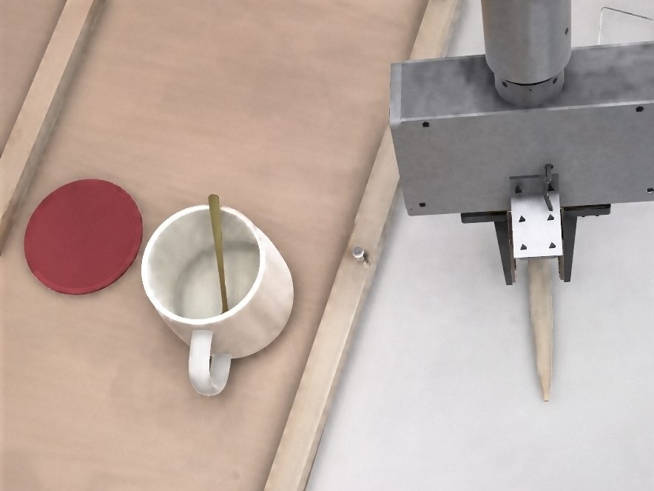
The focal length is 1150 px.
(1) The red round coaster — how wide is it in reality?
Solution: 89 mm
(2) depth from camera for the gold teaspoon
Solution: 736 mm
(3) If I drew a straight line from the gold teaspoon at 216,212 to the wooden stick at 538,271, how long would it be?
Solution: 217 mm
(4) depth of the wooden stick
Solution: 772 mm
